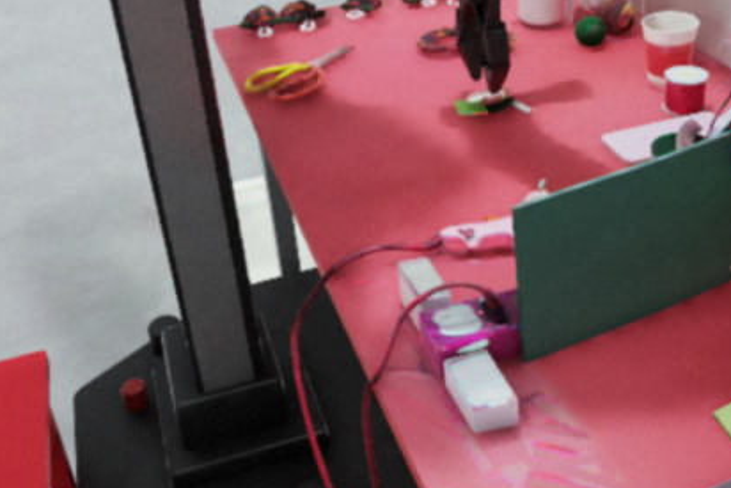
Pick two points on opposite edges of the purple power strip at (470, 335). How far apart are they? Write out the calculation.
Real size ≈ 8.7 cm
Opposite edges: (422, 347), (519, 323)
Size in pixels = sqrt((519 - 422)^2 + (347 - 323)^2) = 100 px
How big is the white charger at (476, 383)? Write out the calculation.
Real size ≈ 6.6 cm
Opposite edges: (460, 356), (502, 427)
Size in pixels = sqrt((502 - 460)^2 + (427 - 356)^2) = 82 px
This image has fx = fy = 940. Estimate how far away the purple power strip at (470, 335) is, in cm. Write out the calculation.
Depth = focal length * real size / size in pixels = 940 * 8.7 / 100 = 81.8 cm
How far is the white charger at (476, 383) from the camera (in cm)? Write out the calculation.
Depth = focal length * real size / size in pixels = 940 * 6.6 / 82 = 75.7 cm
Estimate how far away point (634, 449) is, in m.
0.71
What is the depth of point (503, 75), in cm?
116.3
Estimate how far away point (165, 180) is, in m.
1.11
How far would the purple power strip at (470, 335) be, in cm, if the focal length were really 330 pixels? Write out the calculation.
Depth = focal length * real size / size in pixels = 330 * 8.7 / 100 = 28.7 cm
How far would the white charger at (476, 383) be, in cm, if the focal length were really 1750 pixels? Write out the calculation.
Depth = focal length * real size / size in pixels = 1750 * 6.6 / 82 = 140.9 cm
